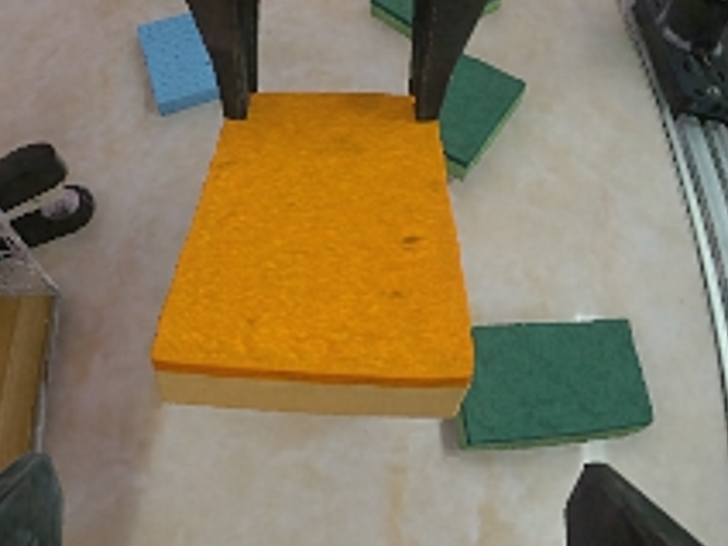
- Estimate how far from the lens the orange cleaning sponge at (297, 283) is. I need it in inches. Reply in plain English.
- Looks like 5.3 inches.
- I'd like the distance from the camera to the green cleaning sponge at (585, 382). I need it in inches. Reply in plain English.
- It's about 12.9 inches away.
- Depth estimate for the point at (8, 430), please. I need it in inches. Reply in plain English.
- About 11.6 inches from the camera.
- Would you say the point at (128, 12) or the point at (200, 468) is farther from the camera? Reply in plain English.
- The more distant is the point at (128, 12).
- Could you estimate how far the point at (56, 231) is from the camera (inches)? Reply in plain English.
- I'd say 14.8 inches.
